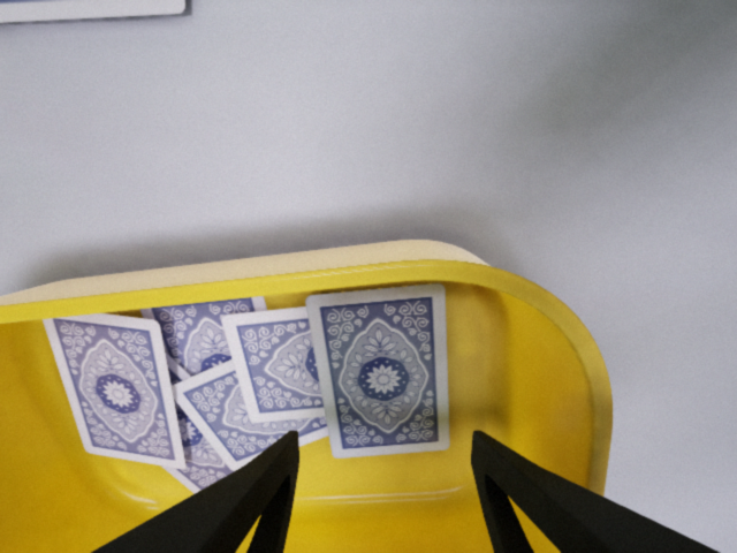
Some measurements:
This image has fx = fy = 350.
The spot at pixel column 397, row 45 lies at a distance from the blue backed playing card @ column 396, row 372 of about 5.0 inches.
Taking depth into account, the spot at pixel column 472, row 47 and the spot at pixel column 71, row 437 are 10.0 inches apart.
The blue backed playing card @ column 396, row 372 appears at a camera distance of 6.1 inches.
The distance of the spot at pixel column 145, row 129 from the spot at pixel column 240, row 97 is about 1.6 inches.
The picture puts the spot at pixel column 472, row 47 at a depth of 4.6 inches.
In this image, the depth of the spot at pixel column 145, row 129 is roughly 5.2 inches.
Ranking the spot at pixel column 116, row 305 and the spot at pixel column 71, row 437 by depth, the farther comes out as the spot at pixel column 71, row 437.
